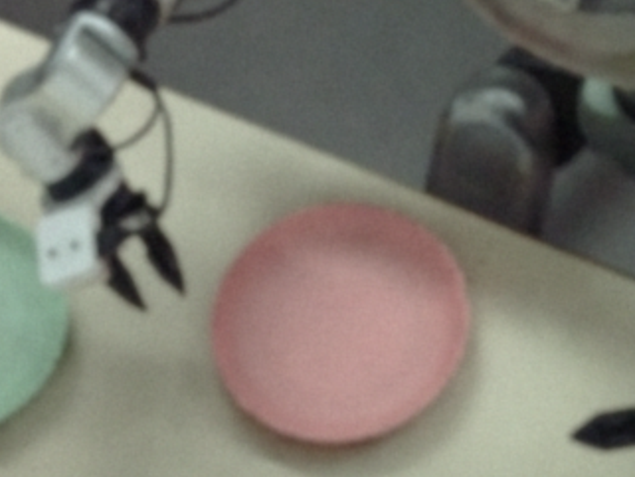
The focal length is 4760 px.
What's the depth to point [273, 94] (cm)? Format: JSON
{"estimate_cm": 452}
Which one is less deep in the scene, point [568, 286] or point [422, 161]? Format: JSON
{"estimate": "point [568, 286]"}
Tell me the distance from the viewpoint to the pink plate at [339, 363]. (Unit: cm) Format: JSON
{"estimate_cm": 354}
Distance of point [147, 286] from the lens (cm)? Format: JSON
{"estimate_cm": 360}
Guess how far point [616, 74] is from the lens. (Unit: cm) Format: JSON
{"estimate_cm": 339}
Compute the depth of point [388, 317] in camera coordinates. (Unit: cm) Format: JSON
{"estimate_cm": 355}
